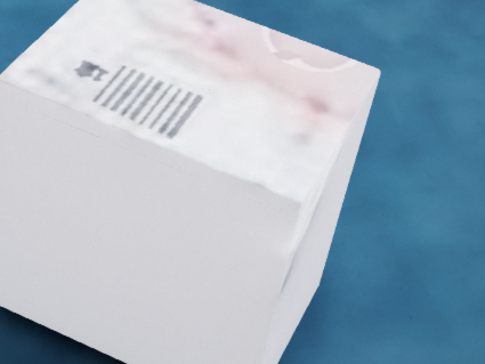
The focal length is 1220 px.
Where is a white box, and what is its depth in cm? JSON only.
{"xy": [175, 115], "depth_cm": 22.9}
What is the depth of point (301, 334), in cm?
27.8
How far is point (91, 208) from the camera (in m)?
0.241
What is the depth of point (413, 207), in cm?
31.3
